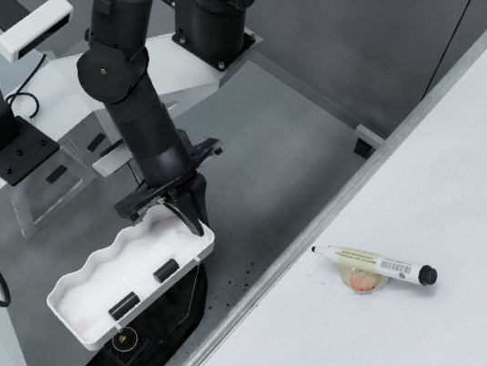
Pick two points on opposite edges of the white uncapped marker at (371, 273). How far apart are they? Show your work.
Actual span ≈ 3.5 cm
Edge pixels: (368, 292), (376, 253)
Apparent span = sqrt((376 - 368)^2 + (292 - 253)^2) = 40 px
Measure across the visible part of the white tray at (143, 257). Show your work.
Actual span ≈ 8.5 cm
Edge pixels: (110, 245), (156, 299)
Apparent span = sqrt((156 - 110)^2 + (299 - 245)^2) = 71 px
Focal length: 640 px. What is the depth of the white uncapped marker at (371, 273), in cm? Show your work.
Depth = focal length * actual span / apparent span = 640 * 3.5 / 40 = 56.0 cm
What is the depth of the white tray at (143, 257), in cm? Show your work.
Depth = focal length * actual span / apparent span = 640 * 8.5 / 71 = 76.6 cm
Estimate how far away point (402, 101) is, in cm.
154.6
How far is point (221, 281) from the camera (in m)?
1.501
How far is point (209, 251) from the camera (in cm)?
77.7
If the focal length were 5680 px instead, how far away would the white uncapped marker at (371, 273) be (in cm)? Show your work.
Depth = focal length * actual span / apparent span = 5680 * 3.5 / 40 = 497.0 cm
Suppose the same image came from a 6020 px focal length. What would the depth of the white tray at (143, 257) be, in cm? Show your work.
Depth = focal length * actual span / apparent span = 6020 * 8.5 / 71 = 720.7 cm
